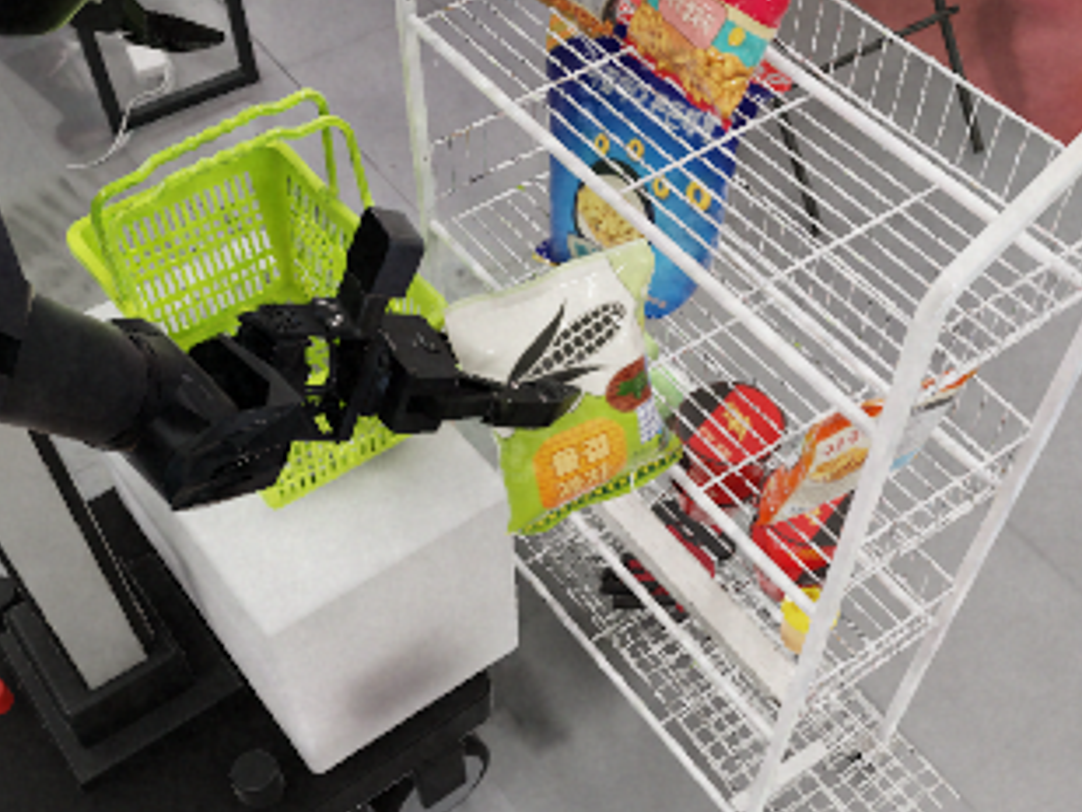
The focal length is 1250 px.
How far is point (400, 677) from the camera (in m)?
1.436
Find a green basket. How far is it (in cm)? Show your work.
Pixel: (281, 169)
Endpoints: (105, 290), (363, 168)
Size in the image = sqrt((363 - 105)^2 + (290 - 168)^2) = 285 px
Physical size: about 28.1 cm
Depth = focal length * physical size / size in the image = 1250 * 28.1 / 285 = 123.2 cm
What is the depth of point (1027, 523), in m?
2.012
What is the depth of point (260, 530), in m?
1.282
